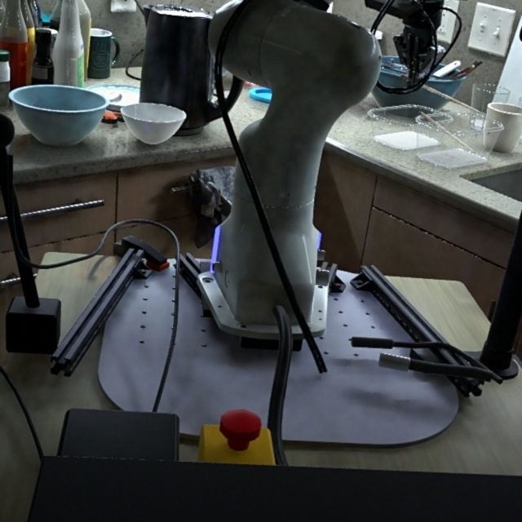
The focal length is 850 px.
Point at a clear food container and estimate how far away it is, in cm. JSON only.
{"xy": [458, 142], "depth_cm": 171.8}
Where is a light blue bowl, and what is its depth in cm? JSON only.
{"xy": [55, 126], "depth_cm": 153.2}
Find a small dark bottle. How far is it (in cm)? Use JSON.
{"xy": [46, 76], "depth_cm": 176.6}
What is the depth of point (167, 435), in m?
0.83
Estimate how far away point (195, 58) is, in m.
1.68
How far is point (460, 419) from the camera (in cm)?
101.0
